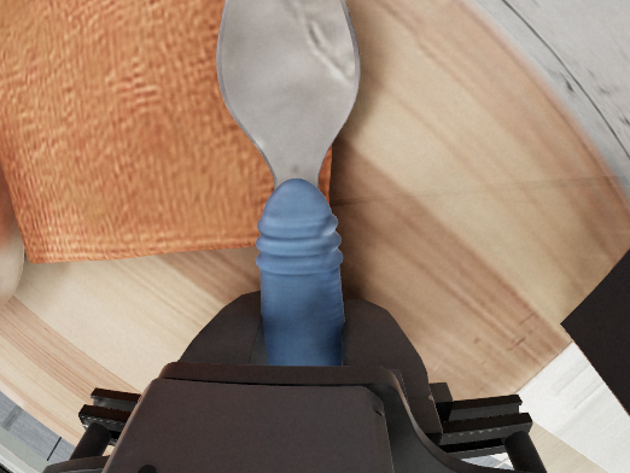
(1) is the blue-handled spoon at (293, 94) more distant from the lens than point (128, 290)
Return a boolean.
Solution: False
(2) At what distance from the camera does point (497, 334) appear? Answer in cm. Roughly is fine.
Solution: 11 centimeters, roughly.
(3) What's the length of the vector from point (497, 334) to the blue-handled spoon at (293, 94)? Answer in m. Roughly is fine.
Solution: About 0.10 meters, straight-line.
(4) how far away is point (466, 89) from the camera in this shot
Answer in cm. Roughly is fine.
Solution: 9 centimeters, roughly.
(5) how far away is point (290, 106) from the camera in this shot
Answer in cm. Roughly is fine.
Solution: Maybe 8 centimeters.
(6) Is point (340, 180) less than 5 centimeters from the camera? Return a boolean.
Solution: False
